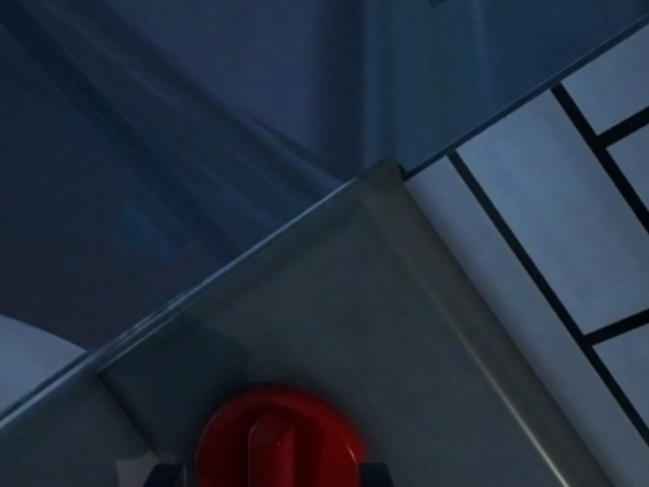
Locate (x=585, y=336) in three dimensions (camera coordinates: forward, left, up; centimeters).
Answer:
(19.6, -6.2, -2.2)

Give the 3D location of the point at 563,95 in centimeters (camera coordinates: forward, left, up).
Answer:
(17.5, -5.1, 3.2)

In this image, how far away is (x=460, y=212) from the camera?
0.198m

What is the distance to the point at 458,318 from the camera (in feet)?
0.634

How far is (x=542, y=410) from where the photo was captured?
200mm

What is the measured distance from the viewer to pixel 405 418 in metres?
0.198

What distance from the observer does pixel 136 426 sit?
8.32 inches

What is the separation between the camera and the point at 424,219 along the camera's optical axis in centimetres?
20.1

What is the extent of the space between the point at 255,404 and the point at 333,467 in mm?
24

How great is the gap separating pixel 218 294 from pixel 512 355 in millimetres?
74

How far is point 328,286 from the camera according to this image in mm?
195

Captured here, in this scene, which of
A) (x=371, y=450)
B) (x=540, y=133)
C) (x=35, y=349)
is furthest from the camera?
(x=35, y=349)

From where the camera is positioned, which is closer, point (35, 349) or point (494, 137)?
point (494, 137)

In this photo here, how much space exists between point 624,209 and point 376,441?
80 mm

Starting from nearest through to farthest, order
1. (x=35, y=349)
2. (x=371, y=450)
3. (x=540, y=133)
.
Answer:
(x=540, y=133)
(x=371, y=450)
(x=35, y=349)

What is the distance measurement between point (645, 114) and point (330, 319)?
0.083 metres

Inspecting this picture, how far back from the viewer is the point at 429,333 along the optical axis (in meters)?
0.193

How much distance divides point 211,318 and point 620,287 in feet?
0.316

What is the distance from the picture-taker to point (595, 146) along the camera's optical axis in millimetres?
177

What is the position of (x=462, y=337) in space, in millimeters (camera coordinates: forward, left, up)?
(193, -32, -22)

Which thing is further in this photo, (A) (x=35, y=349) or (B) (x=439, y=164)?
(A) (x=35, y=349)

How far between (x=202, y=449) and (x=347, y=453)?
0.036 m

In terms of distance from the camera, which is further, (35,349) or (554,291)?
(35,349)
